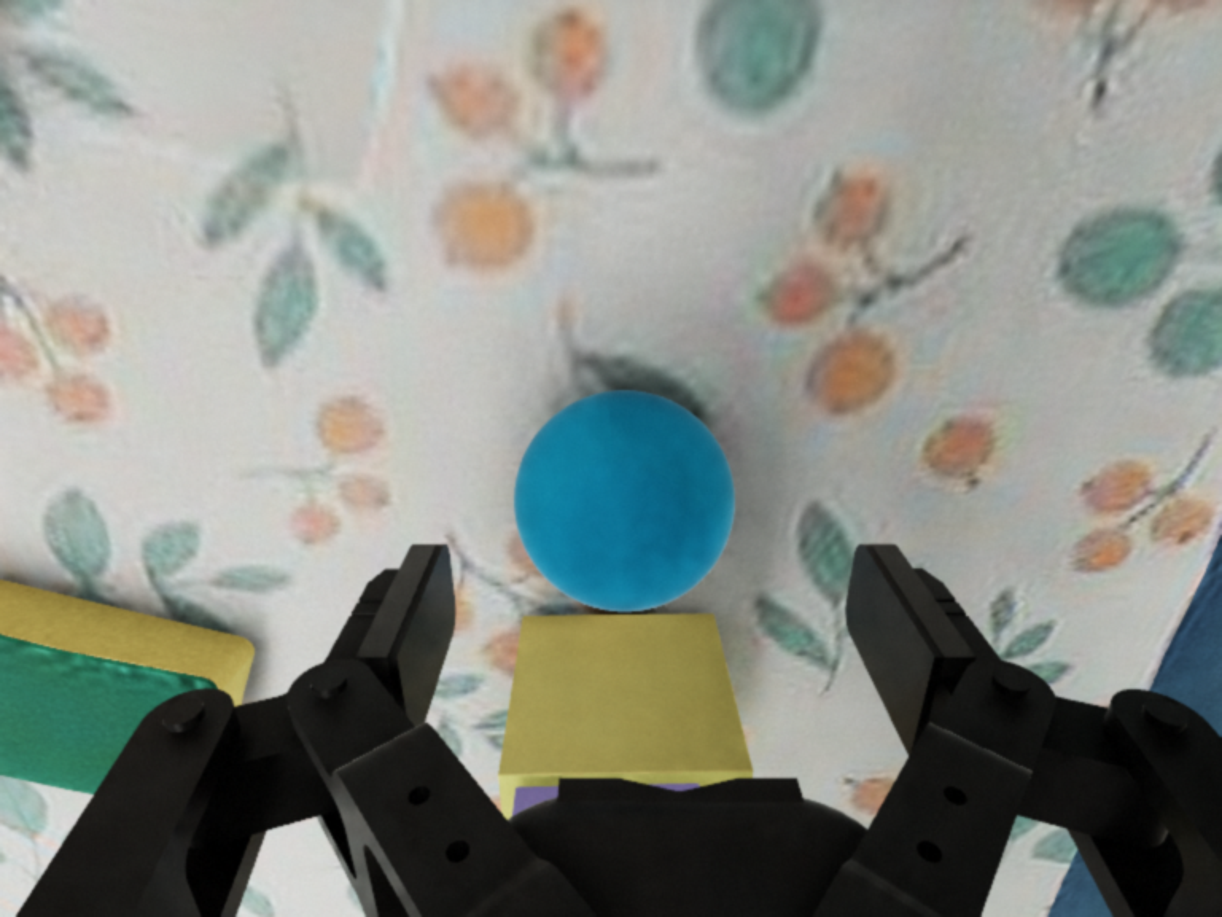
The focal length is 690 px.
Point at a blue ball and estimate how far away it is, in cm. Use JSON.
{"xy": [600, 487], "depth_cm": 16.8}
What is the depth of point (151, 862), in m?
0.077
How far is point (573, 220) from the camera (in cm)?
19.5
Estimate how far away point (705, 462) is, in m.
0.177
